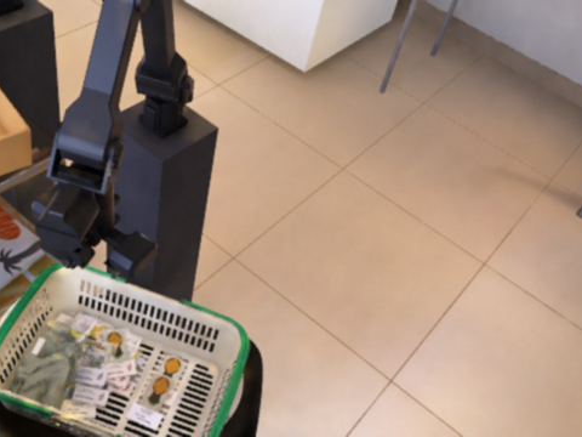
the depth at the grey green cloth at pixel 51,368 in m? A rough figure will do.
1.2
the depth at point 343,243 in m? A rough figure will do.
2.2
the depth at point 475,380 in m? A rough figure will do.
1.9
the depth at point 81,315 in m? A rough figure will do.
1.3
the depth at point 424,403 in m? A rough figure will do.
1.8
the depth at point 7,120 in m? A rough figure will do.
1.1
